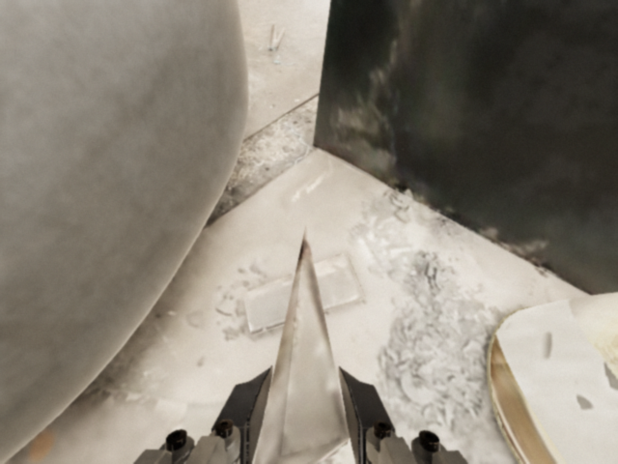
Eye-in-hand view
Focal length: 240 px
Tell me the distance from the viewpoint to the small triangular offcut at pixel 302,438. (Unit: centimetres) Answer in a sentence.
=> The depth is 11.2 centimetres.
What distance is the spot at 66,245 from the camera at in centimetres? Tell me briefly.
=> Approximately 9.9 centimetres.
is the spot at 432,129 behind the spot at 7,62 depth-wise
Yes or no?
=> Yes.
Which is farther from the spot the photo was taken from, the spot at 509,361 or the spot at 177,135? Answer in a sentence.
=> The spot at 509,361 is the more distant one.
